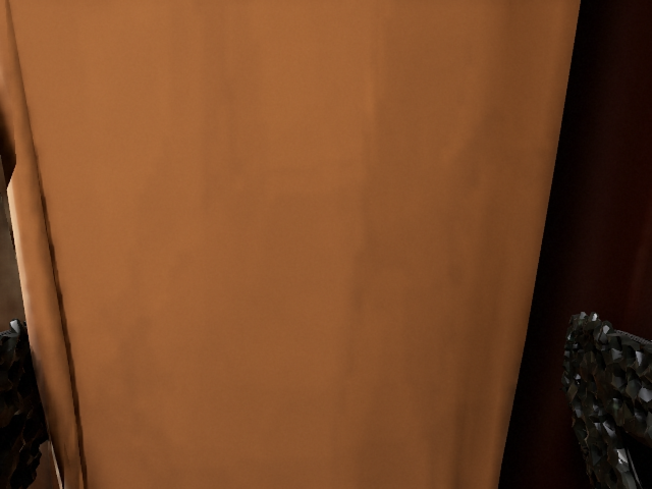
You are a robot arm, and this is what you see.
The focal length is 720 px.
vertical offset of the spot at pixel (617, 20) from the tool axis in the gripper's own frame?
a: up by 56 mm
b: down by 56 mm
Answer: a: up by 56 mm
Please check if the fingers are aligned to the spot at pixel (534, 444) within 40 mm.
a: Yes
b: No
Answer: b: No
How far do the arm's fingertips sit from the spot at pixel (4, 230)?
a: 145 mm
b: 303 mm
Answer: b: 303 mm
what sideways move puts the gripper in line with the spot at pixel (617, 20)?
a: right by 52 mm
b: left by 52 mm
Answer: a: right by 52 mm
